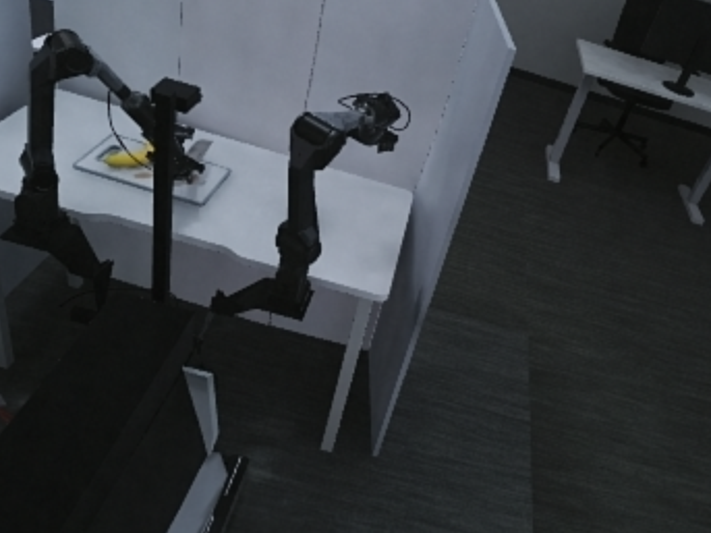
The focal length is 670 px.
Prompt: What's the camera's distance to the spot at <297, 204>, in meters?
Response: roughly 1.48 metres

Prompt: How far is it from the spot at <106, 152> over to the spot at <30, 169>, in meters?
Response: roughly 0.47 metres

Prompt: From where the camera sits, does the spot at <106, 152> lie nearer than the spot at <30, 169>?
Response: no

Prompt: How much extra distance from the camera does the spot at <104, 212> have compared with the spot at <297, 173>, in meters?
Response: roughly 0.40 metres

